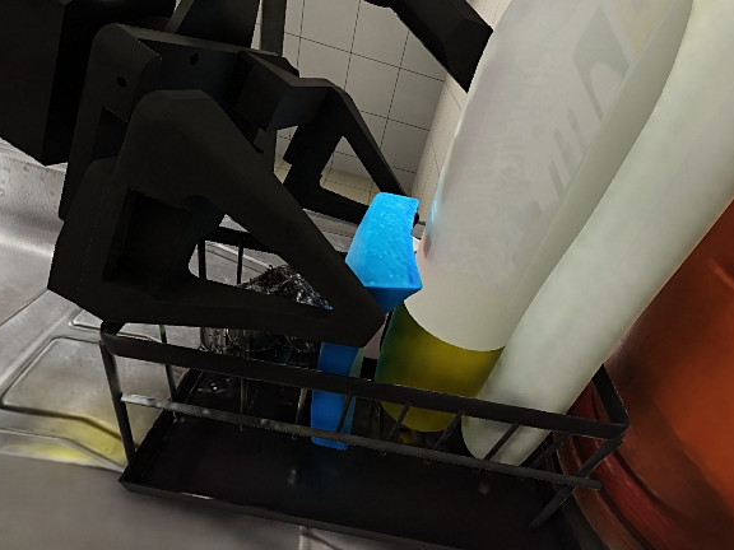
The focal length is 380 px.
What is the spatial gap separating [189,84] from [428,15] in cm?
58.0

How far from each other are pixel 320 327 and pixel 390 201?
78 mm

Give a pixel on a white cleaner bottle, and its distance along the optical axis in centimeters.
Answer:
(707, 102), 9.0 centimeters

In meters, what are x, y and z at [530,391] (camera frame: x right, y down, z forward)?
(0.070, 0.049, 0.154)

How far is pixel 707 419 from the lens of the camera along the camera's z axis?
0.545ft

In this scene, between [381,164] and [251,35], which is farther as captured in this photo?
[381,164]

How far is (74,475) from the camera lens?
0.651 feet

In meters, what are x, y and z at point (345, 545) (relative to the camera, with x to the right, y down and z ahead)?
(-0.009, 0.138, 0.194)

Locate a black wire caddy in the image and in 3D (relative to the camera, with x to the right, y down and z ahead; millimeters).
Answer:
(410, 485), at (27, 124, 221)

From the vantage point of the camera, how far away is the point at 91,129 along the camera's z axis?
0.110 m

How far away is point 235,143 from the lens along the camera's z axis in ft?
0.310

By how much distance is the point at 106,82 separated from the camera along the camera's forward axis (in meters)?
0.103

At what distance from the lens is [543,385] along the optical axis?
0.491 feet

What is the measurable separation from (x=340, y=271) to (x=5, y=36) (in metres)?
0.118

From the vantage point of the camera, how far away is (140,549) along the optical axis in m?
0.180

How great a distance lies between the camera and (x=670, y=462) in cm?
18.6

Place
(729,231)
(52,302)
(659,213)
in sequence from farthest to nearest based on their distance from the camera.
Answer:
(52,302) → (729,231) → (659,213)

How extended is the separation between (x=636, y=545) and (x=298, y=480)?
0.622ft

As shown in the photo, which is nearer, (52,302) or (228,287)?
(228,287)
